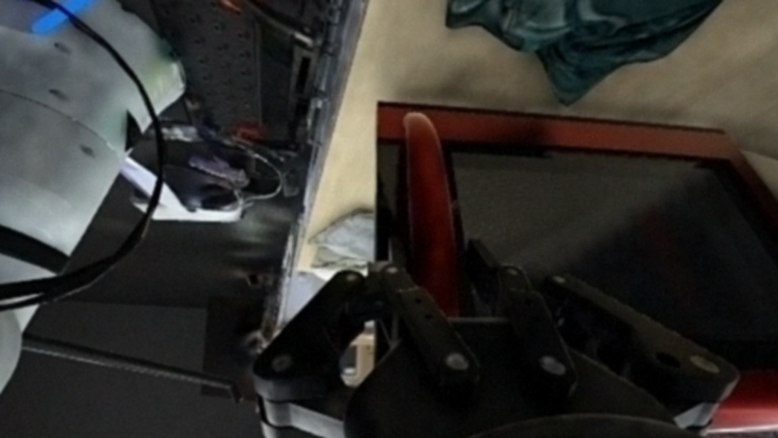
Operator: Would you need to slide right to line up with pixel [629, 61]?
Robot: yes
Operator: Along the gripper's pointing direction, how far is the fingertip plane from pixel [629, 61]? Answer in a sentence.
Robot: In the pointing direction, the distance still to close between the jaws and pixel [629, 61] is 10.5 centimetres.
